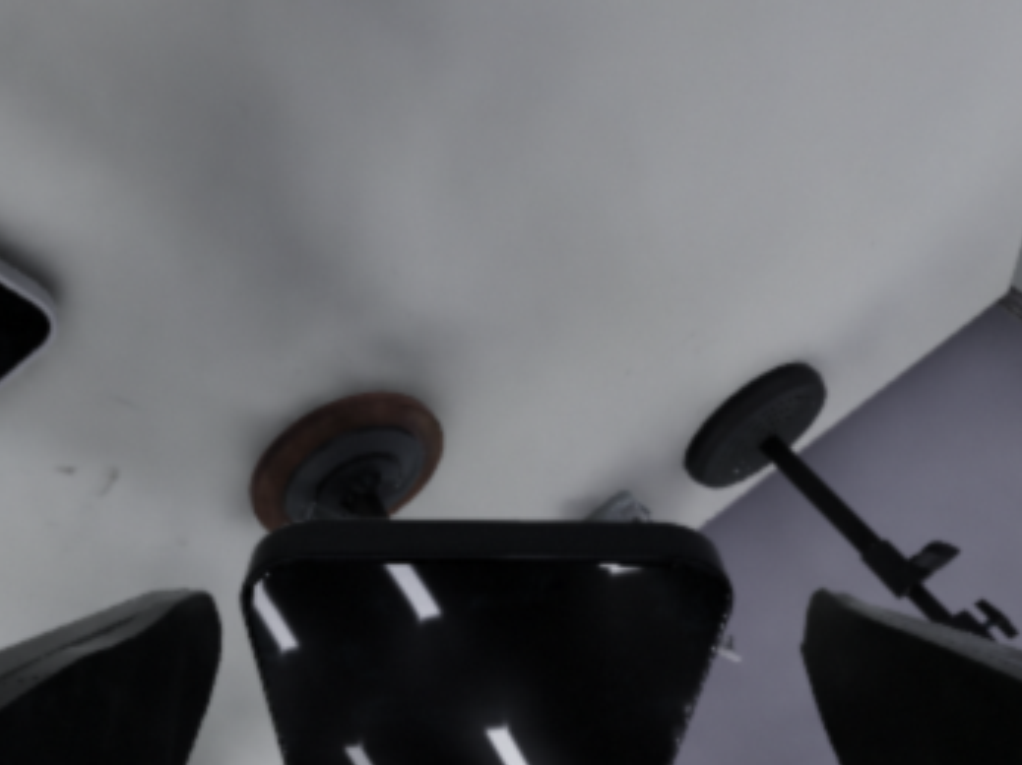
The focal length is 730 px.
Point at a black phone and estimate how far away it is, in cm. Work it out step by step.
Location: (435, 695)
Edge pixels: (274, 731), (685, 731)
Apparent span = 685 - 274 = 411 px
Physical span: about 7.1 cm
Distance = focal length * physical span / apparent span = 730 * 7.1 / 411 = 12.6 cm
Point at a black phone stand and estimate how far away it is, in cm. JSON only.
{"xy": [784, 394], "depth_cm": 49.0}
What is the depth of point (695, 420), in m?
0.498
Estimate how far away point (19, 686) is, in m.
0.067
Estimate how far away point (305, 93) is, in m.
0.214
